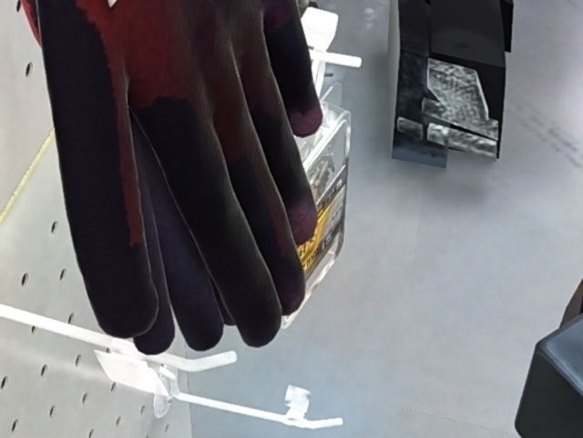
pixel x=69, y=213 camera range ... 30cm
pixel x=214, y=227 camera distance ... 35cm
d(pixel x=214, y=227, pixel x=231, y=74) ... 4cm
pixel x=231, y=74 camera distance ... 34cm
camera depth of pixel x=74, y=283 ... 59cm
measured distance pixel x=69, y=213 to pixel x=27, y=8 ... 5cm
